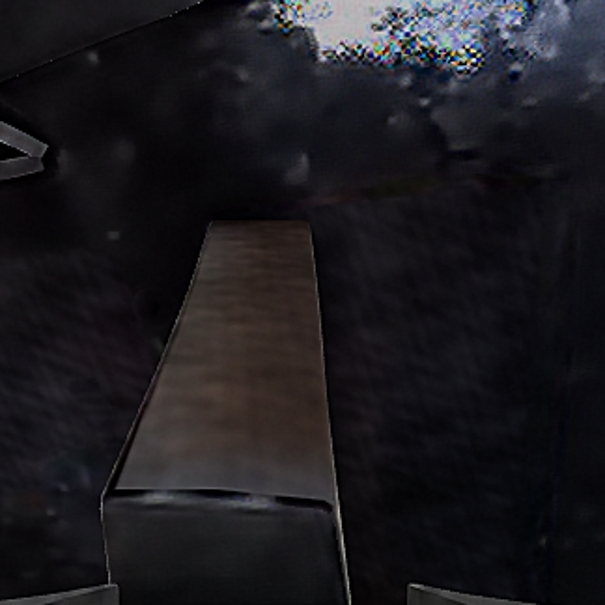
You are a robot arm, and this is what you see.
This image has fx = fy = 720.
(1) does the spot at pixel 45,146 sit further than 20 centimeters away from the lens
Write 1 for yes and 0 for no.
Solution: 1
(2) Pick the farther one: the spot at pixel 241,294 or the spot at pixel 172,10.
Solution: The spot at pixel 172,10.
(3) How far is the spot at pixel 10,32 to the spot at pixel 45,146?
Solution: Around 6.4 centimeters.
(4) What is the Euclidean distance between the spot at pixel 168,402 and the spot at pixel 241,294?
Solution: Around 9.1 centimeters.
(5) Camera-wise, the spot at pixel 10,32 or the spot at pixel 310,505, which is closer?
Solution: The spot at pixel 310,505.
